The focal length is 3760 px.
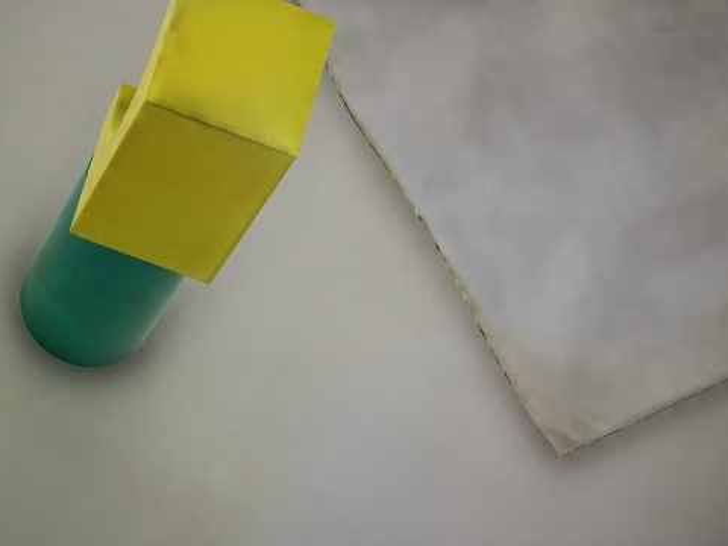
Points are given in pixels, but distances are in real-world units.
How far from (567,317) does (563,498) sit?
4.1 centimetres

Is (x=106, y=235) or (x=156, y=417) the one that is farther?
(x=156, y=417)

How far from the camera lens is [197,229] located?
2.317ft

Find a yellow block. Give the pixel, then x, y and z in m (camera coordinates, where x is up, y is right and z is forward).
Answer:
[182,112], at (0.028, -0.032, 0.669)

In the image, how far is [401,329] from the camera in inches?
31.61

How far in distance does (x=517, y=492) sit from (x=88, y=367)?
9.5 cm

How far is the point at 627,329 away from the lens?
32.19 inches

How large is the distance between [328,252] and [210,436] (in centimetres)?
5.2

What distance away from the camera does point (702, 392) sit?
2.688 feet

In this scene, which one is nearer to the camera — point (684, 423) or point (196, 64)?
point (196, 64)

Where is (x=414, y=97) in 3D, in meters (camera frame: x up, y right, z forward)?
(0.038, 0.011, 0.824)

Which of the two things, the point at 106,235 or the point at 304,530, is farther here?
the point at 304,530

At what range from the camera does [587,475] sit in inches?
31.61

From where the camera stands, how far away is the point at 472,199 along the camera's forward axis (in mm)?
818

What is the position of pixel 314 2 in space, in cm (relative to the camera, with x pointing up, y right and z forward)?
(5.9, -1.1, 82.4)

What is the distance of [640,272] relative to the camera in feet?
2.704

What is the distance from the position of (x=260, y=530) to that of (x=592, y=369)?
0.086 meters

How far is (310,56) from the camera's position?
681 millimetres
